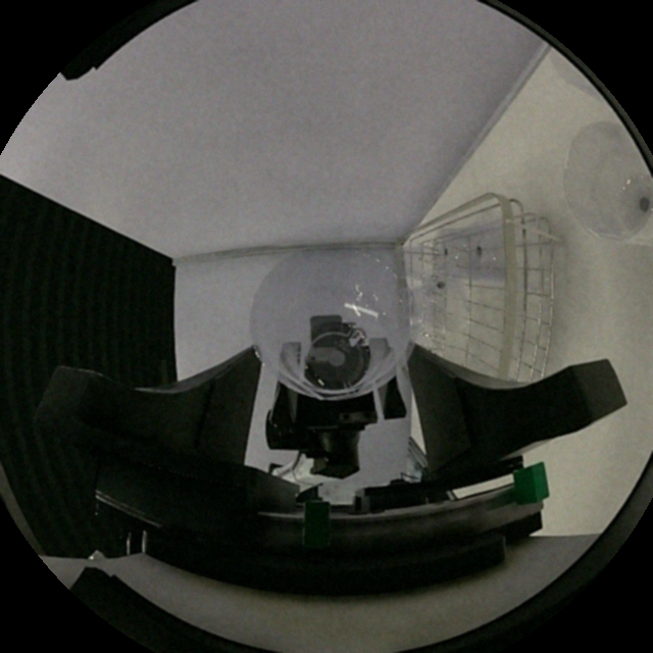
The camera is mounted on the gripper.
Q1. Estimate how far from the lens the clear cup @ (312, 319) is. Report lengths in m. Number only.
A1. 0.192

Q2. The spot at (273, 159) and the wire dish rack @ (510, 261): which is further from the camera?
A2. spot at (273, 159)

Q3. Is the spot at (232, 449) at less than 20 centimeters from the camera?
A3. yes

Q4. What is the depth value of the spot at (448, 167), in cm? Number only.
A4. 42.8

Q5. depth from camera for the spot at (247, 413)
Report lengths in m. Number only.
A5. 0.124

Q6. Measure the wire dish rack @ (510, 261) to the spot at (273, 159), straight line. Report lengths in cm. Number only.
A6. 44.5

